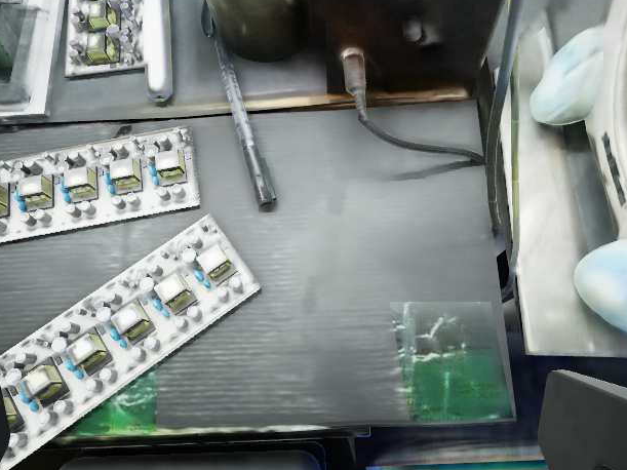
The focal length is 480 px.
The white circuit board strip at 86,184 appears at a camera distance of 349 millimeters.
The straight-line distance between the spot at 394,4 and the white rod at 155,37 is 198 millimeters.
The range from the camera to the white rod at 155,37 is 390 millimeters.
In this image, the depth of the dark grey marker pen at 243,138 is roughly 364 millimeters.
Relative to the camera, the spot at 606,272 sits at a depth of 279 millimeters.
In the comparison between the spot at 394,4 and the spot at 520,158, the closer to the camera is the spot at 394,4.
